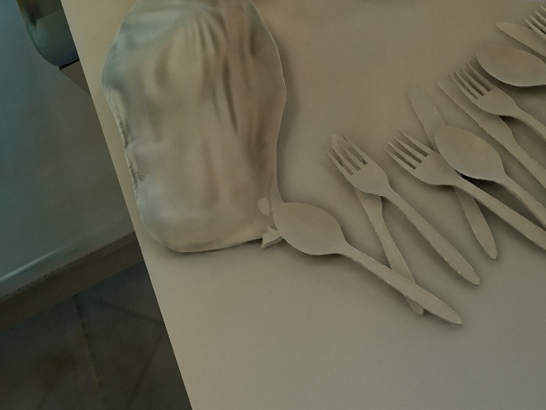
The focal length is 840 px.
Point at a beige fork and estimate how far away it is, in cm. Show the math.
Position in the image: (372, 178)
Edges: (359, 169), (475, 285)
Apparent size = √((475 − 359)² + (285 − 169)²) = 164 px
Physical size ≈ 12.0 cm
Depth = focal length × physical size ÷ apparent size = 840 × 12.0 ÷ 164 = 61.5 cm
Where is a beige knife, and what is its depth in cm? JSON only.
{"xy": [525, 32], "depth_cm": 63.9}
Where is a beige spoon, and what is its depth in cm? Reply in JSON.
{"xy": [326, 231], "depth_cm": 59.4}
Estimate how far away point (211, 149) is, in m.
0.61
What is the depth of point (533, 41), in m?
0.63
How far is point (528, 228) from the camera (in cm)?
55.5
